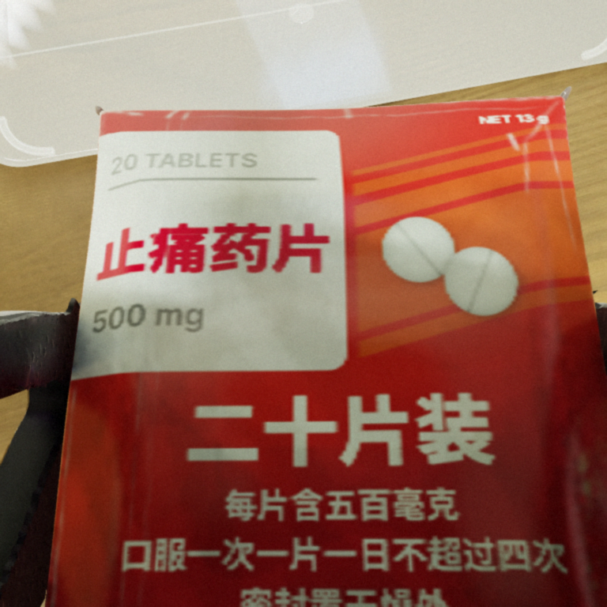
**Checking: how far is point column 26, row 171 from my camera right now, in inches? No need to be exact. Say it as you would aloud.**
ten inches

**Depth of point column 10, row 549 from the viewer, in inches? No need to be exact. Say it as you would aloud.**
three inches

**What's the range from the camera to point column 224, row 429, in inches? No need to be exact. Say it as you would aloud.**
three inches

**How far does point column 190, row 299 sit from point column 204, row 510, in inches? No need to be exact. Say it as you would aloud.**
one inch

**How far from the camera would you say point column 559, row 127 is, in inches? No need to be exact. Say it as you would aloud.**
three inches

